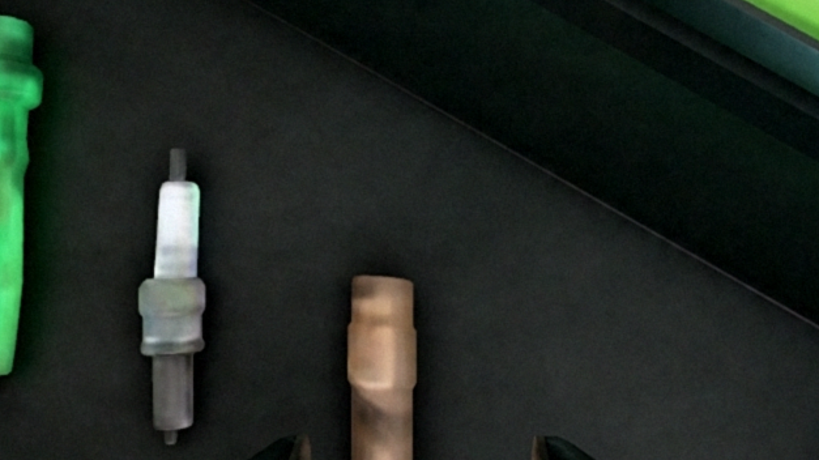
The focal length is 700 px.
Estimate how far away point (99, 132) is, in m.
0.186
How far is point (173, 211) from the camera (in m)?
0.172
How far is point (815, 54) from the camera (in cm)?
9.9
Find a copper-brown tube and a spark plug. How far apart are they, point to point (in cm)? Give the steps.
Copper-brown tube: pixel (375, 301), depth ≈ 16.5 cm
Spark plug: pixel (173, 396), depth ≈ 16.6 cm
Offset across the image ≈ 5.3 cm
Depth offset = 16.6 - 16.5 = 0.1 cm
Total distance = √(offset across the image² + depth offset²) = √(5.3² + 0.1²) = 5.3 cm
